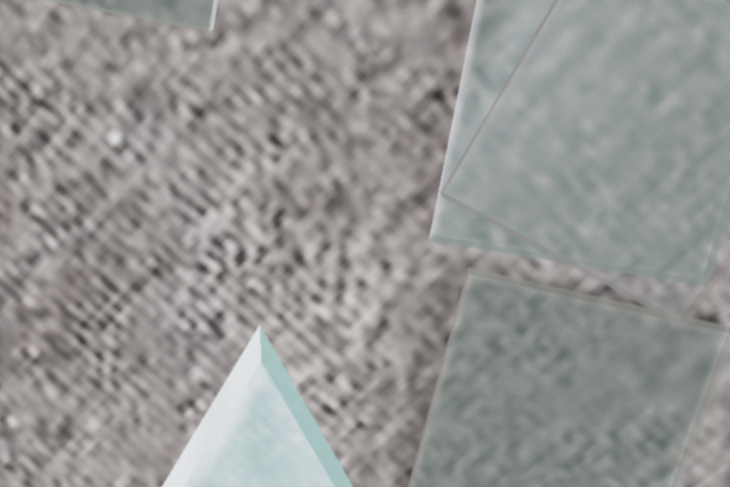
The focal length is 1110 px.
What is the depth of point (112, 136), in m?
0.216
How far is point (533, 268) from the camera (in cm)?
21.0
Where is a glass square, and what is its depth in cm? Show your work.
Location: (566, 390)
Edge pixels: (436, 384), (694, 447)
Size in pixels = sqrt((694 - 436)^2 + (447 - 384)^2) = 266 px
Physical size: about 5.0 cm
Depth = focal length * physical size / size in pixels = 1110 * 5.0 / 266 = 20.9 cm
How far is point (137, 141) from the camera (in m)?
0.215
